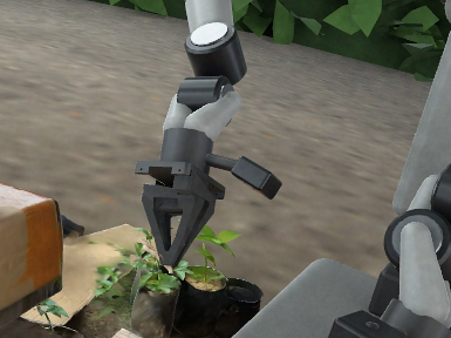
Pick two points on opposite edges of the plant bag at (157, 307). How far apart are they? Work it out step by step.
Physical size: about 8.0 cm
Opposite edges: (133, 303), (174, 311)
Size in pixels = sqrt((174 - 133)^2 + (311 - 303)^2) = 42 px
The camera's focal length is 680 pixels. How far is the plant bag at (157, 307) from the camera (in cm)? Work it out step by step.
Distance from the camera = focal length * physical size / size in pixels = 680 * 8.0 / 42 = 129.5 cm
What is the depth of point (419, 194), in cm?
59.2
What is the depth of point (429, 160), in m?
0.965
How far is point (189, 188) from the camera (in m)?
0.688
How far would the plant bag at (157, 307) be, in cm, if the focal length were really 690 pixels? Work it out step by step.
Distance from the camera = focal length * physical size / size in pixels = 690 * 8.0 / 42 = 131.4 cm
